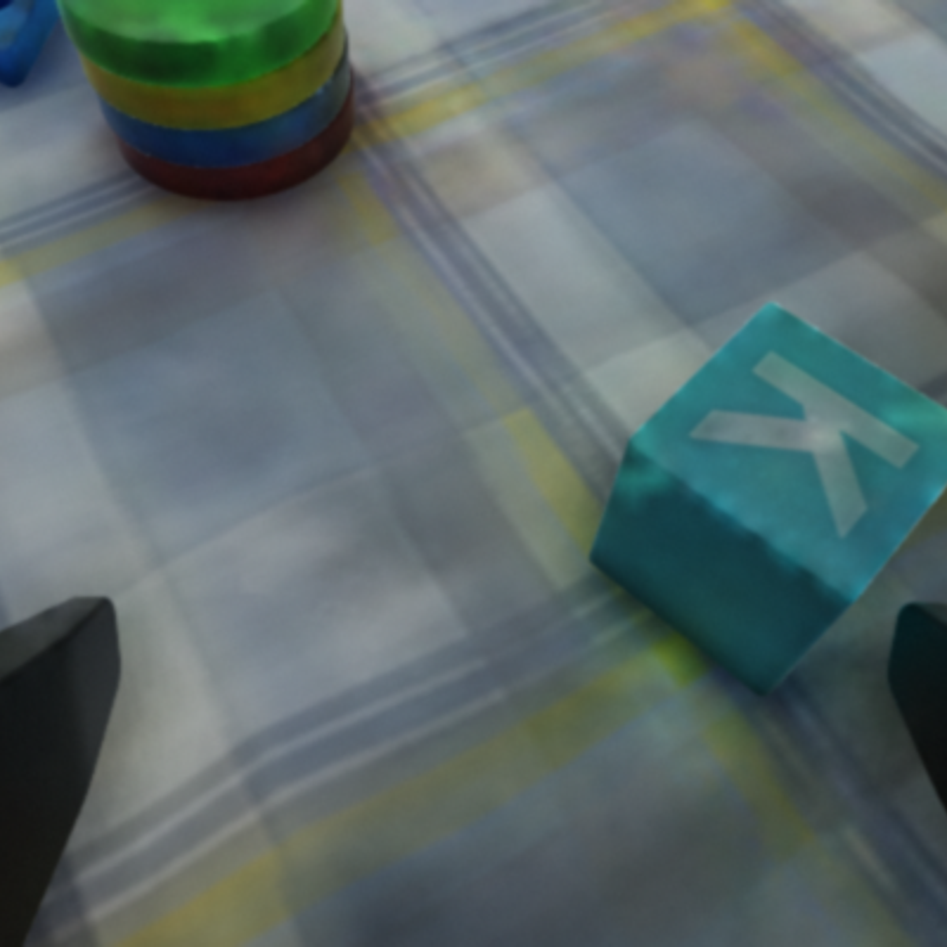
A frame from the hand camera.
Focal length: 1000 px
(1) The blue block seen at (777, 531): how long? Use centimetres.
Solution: 4.0 cm
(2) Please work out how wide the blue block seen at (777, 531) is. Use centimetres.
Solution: 2.8 cm
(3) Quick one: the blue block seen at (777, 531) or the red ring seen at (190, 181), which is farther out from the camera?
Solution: the red ring
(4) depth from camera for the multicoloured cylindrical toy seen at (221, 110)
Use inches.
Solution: 6.1 in
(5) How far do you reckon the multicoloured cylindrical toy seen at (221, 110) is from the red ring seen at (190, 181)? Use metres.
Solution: 0.018 m
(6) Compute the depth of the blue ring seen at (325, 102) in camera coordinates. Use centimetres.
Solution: 16.7 cm
